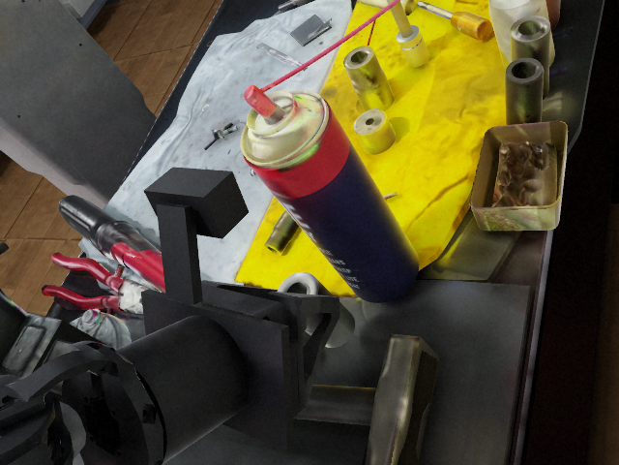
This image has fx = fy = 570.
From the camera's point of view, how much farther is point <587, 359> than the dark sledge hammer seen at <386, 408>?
66.2 cm

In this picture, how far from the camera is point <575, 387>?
98.6 cm

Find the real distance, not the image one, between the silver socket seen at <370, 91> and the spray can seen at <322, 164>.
24.0 cm

